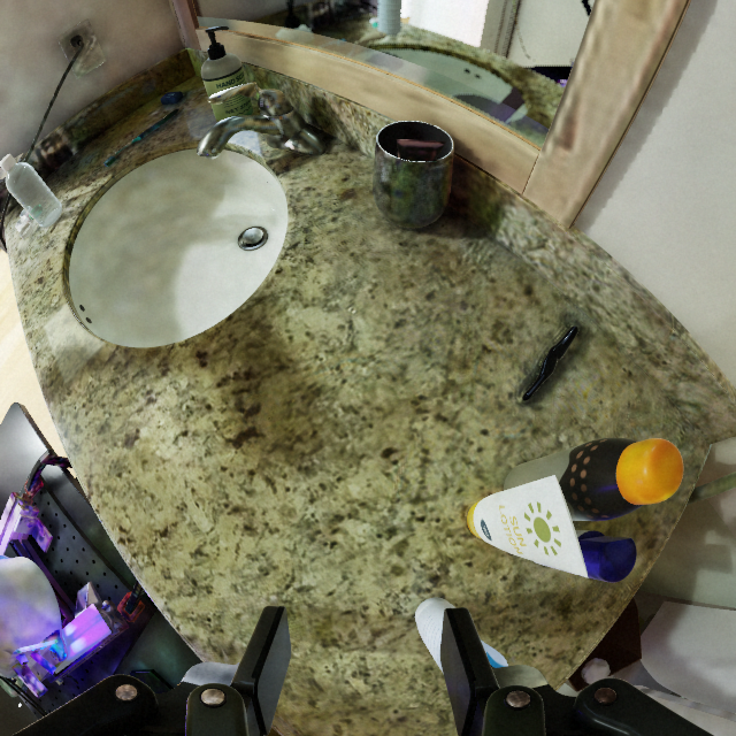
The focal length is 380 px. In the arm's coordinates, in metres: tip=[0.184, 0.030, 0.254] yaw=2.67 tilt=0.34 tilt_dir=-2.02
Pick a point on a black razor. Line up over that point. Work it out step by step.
Black razor: at (561, 345)
Spot straight below the gripper: (369, 549)
Error right in the picture ≈ 0.200 m
Error up in the picture ≈ 0.189 m
Picture right, in the arm's axes = (cos(yaw), sin(yaw)) = (cos(2.67), sin(2.67)) = (-0.891, 0.454)
Picture up, in the arm's axes = (-sin(yaw), cos(yaw)) = (-0.454, -0.891)
Move = error right × picture right + error up × picture up = 0.200 × (-0.891, 0.454) + 0.189 × (-0.454, -0.891) = (-0.264, -0.078) m
Target = tip + move = (0.184, 0.030) + (-0.264, -0.078) = (-0.080, -0.048) m
Length of the move = √((-0.264)² + (-0.078)²) = 0.275 m
Lined up to begin with (within 0.02 m)? 0.275 ≥ 0.02, so no
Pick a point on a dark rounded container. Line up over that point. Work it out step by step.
Dark rounded container: at (413, 186)
Spot straight below the gripper: (369, 549)
Error right in the picture ≈ 0.045 m
Error up in the picture ≈ 0.332 m
Picture right, in the arm's axes = (cos(yaw), sin(yaw)) = (cos(2.67), sin(2.67)) = (-0.891, 0.454)
Picture up, in the arm's axes = (-sin(yaw), cos(yaw)) = (-0.454, -0.891)
Move = error right × picture right + error up × picture up = 0.045 × (-0.891, 0.454) + 0.332 × (-0.454, -0.891) = (-0.191, -0.275) m
Target = tip + move = (0.184, 0.030) + (-0.191, -0.275) = (-0.007, -0.245) m
Length of the move = √((-0.191)² + (-0.275)²) = 0.335 m
Lined up to begin with (within 0.02 m)? 0.335 ≥ 0.02, so no
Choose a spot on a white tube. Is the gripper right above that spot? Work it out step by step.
White tube: at (549, 526)
Spot straight below the gripper: (369, 549)
Error right in the picture ≈ 0.098 m
Error up in the picture ≈ 0.023 m
Picture right, in the arm's axes = (cos(yaw), sin(yaw)) = (cos(2.67), sin(2.67)) = (-0.891, 0.454)
Picture up, in the arm's axes = (-sin(yaw), cos(yaw)) = (-0.454, -0.891)
Move = error right × picture right + error up × picture up = 0.098 × (-0.891, 0.454) + 0.023 × (-0.454, -0.891) = (-0.098, 0.024) m
Target = tip + move = (0.184, 0.030) + (-0.098, 0.024) = (0.086, 0.054) m
Length of the move = √((-0.098)² + 0.024²) = 0.101 m
Lined up (within 0.02 m)? 0.101 ≥ 0.02, so no
